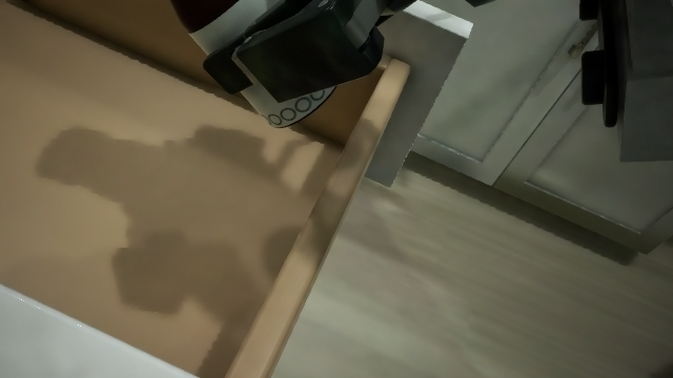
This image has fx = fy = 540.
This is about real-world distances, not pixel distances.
need distance the spot at (481, 175) to the spot at (58, 265)
120cm
Who's farther from the camera here, the spot at (167, 365) or the spot at (481, 175)?
the spot at (481, 175)
Can you tell how far the spot at (613, 287) is from the camera?
140cm
